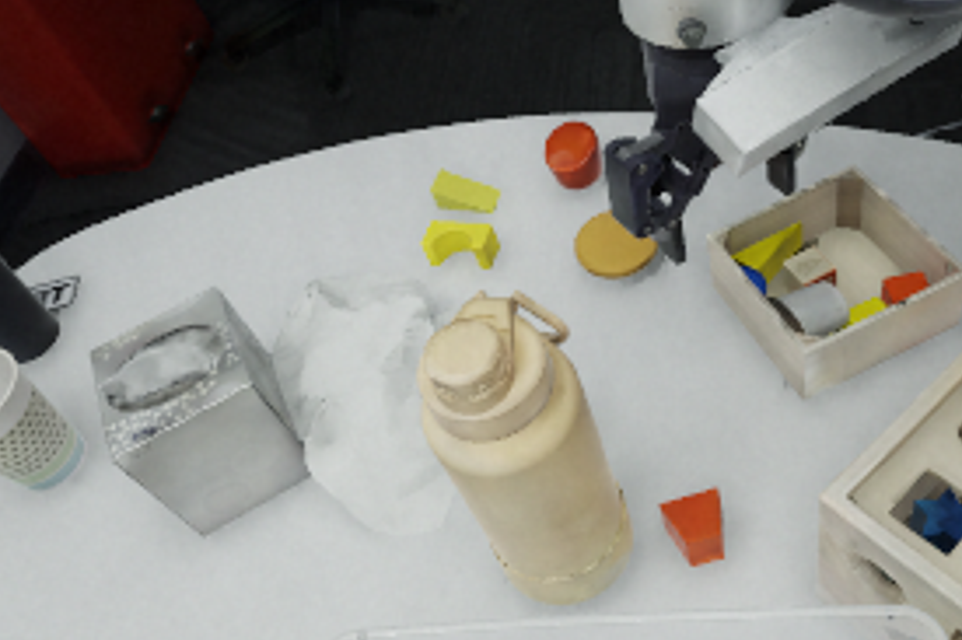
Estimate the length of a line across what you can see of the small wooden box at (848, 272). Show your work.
True span ≈ 14.5 cm
Edges: (743, 325), (926, 233)
Span in pixels = √((926 - 743)² + (325 - 233)²) = 205 px
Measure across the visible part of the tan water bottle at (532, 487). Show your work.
True span ≈ 8.4 cm
Edges: (476, 517), (605, 449)
Span in pixels = √((605 - 476)² + (517 - 449)²) = 146 px
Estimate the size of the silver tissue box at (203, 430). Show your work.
True span ≈ 16.7 cm
Edges: (146, 322), (247, 513)
Span in pixels = √((247 - 146)² + (513 - 322)²) = 216 px
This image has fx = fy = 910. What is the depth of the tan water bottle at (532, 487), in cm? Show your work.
Depth = focal length × true span / span in pixels = 910 × 8.4 / 146 = 52.4 cm
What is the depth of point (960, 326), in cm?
67.1
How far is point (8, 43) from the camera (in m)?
1.967
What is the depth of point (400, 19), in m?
2.389
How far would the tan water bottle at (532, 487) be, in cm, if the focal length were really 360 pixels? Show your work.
Depth = focal length × true span / span in pixels = 360 × 8.4 / 146 = 20.7 cm
